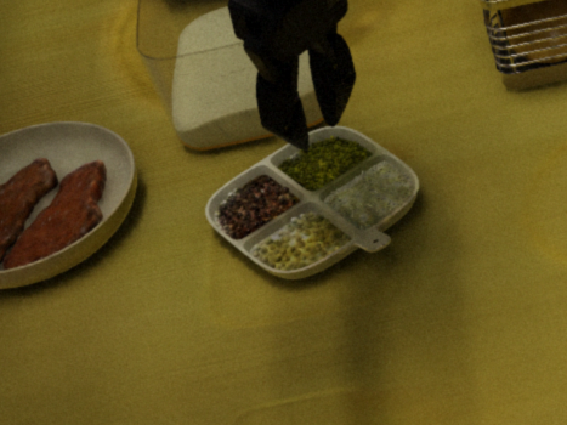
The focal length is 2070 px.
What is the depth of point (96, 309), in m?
1.780
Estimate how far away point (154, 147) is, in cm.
194.2
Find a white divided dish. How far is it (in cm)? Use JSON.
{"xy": [368, 238], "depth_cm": 174.7}
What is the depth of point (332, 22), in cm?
168.1
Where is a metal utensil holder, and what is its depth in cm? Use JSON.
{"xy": [519, 74], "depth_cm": 188.4}
